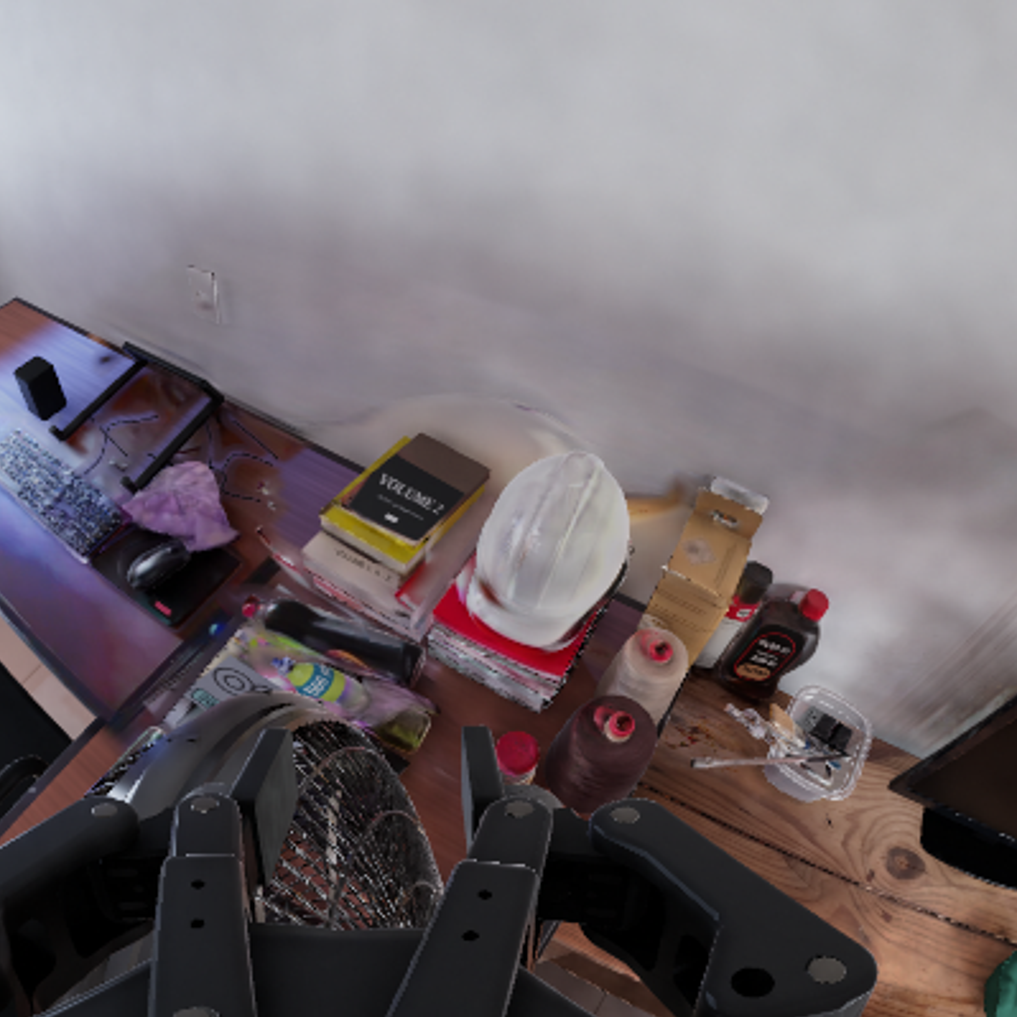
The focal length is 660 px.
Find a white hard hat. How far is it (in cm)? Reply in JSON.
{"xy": [564, 551], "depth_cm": 79.2}
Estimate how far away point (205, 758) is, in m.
0.263
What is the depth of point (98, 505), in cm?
115.6
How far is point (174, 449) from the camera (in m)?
1.276
